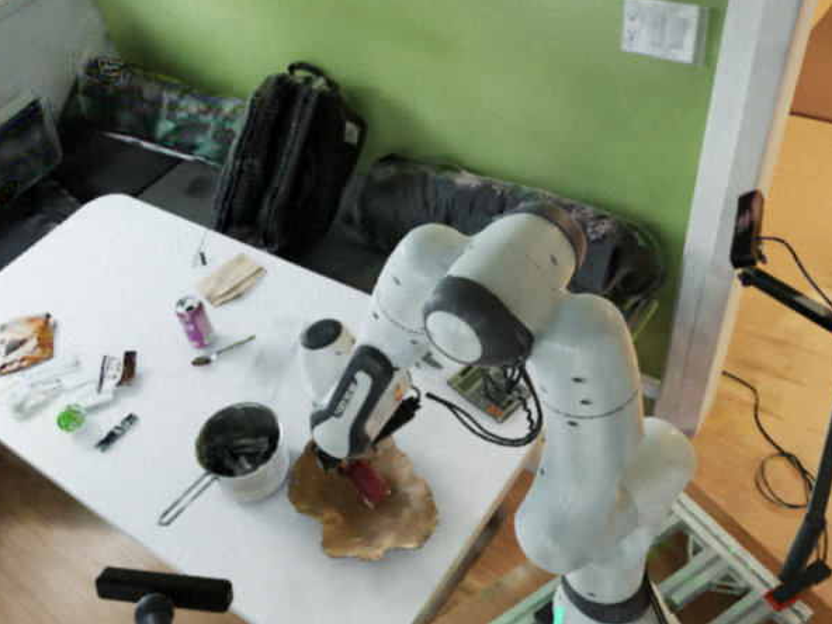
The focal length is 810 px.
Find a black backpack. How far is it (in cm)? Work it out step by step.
Location: (286, 146)
Opposite edges: (236, 136), (349, 183)
Span in the image = √((349 - 236)² + (183 - 136)²) = 122 px
Actual span ≈ 34.8 cm
Distance from the camera = focal length · actual span / span in the image = 810 · 34.8 / 122 = 231.0 cm
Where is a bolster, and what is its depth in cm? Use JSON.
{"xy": [145, 103], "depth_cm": 275.3}
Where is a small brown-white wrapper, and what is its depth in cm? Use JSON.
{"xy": [127, 366], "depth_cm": 186.7}
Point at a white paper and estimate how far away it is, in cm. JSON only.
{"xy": [277, 346], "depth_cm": 185.2}
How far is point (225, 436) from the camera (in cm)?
164.9
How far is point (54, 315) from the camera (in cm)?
207.2
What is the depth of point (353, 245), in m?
2.375
